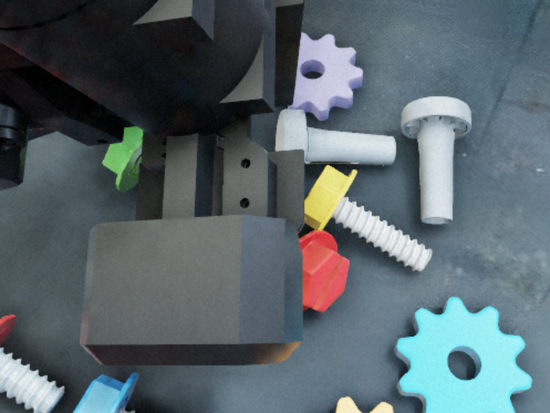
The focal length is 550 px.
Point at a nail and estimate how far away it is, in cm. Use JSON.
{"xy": [327, 153], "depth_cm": 25.4}
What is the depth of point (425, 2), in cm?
32.6
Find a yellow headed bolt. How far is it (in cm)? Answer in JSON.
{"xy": [377, 233], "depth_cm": 23.7}
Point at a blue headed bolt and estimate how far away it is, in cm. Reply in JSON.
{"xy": [101, 410], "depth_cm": 18.9}
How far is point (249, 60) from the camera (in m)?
0.148
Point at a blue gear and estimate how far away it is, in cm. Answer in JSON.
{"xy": [439, 331], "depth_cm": 22.4}
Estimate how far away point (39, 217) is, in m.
0.258
